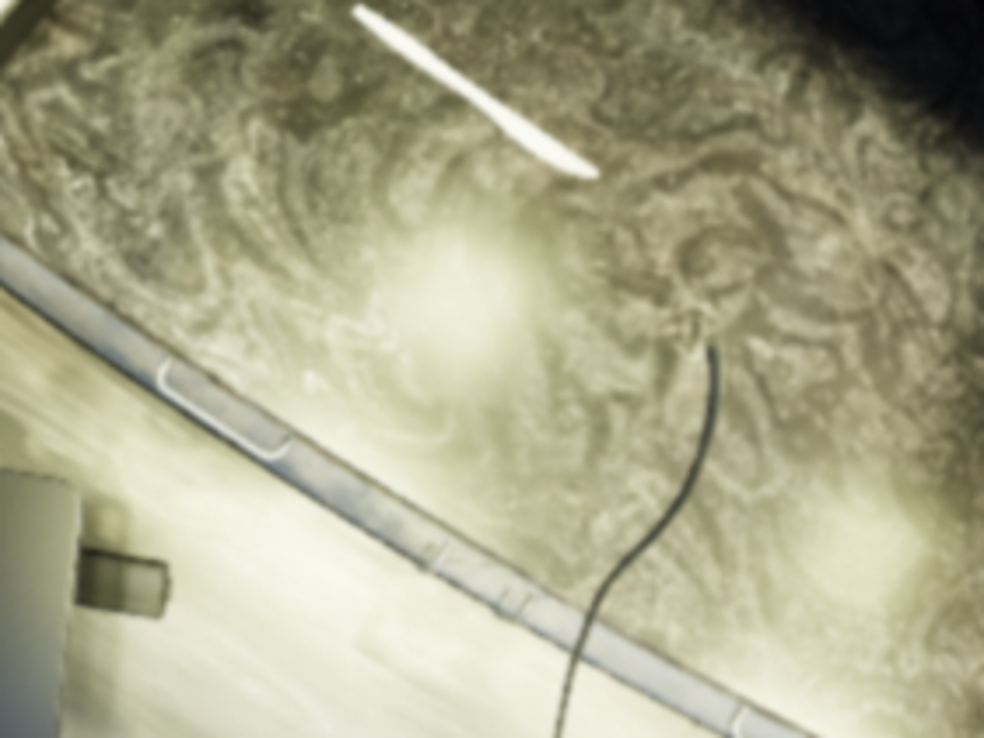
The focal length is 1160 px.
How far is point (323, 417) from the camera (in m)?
0.662
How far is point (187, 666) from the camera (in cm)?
131.0
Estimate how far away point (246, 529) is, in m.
1.372
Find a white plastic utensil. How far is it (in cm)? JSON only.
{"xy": [428, 61], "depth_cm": 73.2}
